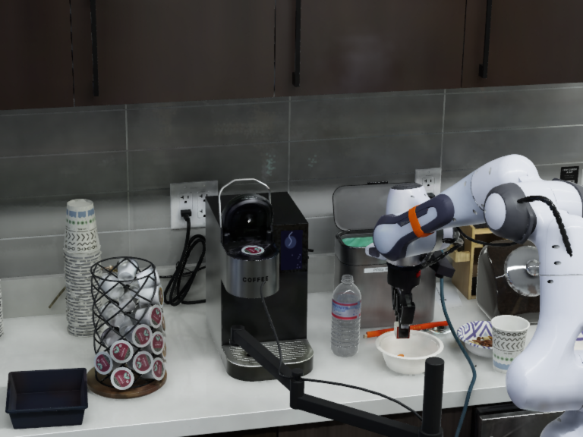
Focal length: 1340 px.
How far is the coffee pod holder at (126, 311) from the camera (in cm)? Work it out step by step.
Physical size ≈ 31.4 cm
Edge pixels: (126, 256), (126, 398)
Size in the image = 398 - 256 = 142 px
Depth = focal length · physical size / size in the image = 1340 · 31.4 / 142 = 296.3 cm
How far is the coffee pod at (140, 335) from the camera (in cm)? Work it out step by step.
Physical size ≈ 4.9 cm
Edge pixels: (133, 343), (149, 327)
Size in the image = √((149 - 133)² + (343 - 327)²) = 23 px
Depth = focal length · physical size / size in the image = 1340 · 4.9 / 23 = 285.5 cm
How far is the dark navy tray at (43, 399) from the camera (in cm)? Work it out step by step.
Physical size ≈ 16.8 cm
Edge pixels: (6, 400), (87, 396)
Size in the image = √((87 - 6)² + (400 - 396)²) = 81 px
Depth = focal length · physical size / size in the image = 1340 · 16.8 / 81 = 277.9 cm
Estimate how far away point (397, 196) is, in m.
2.90
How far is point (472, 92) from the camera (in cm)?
340.4
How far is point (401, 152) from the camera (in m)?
3.41
